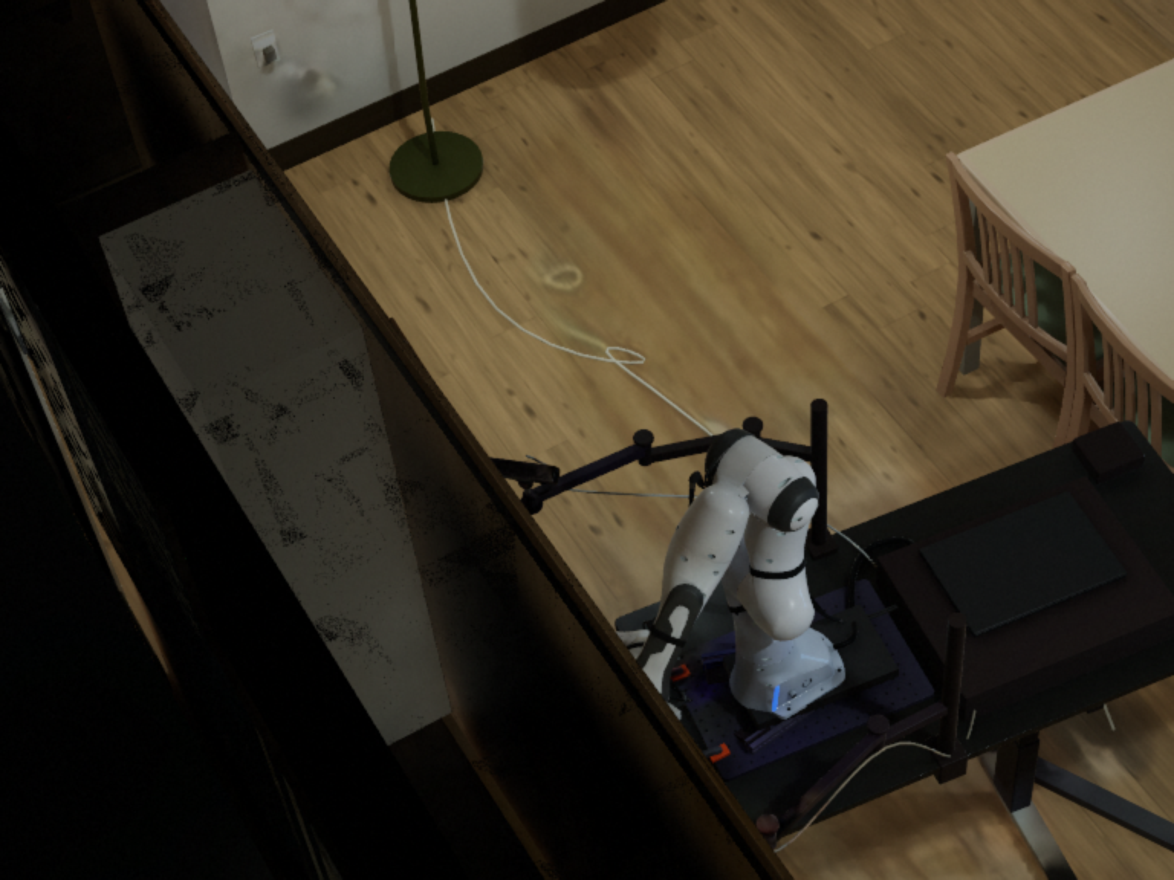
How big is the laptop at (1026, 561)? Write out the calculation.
Real span ~ 34.4 cm
Endpoints: (945, 594), (1098, 532)
Apparent span = sqrt((1098 - 945)**2 + (594 - 532)**2) = 165 px
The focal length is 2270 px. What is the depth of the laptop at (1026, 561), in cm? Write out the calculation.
Distance = focal length * real span / apparent span = 2270 * 34.4 / 165 = 473.3 cm
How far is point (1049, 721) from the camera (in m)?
4.404
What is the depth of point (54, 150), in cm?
407.8
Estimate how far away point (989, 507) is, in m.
4.742
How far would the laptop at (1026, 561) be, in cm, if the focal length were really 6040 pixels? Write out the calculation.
Distance = focal length * real span / apparent span = 6040 * 34.4 / 165 = 1259.2 cm
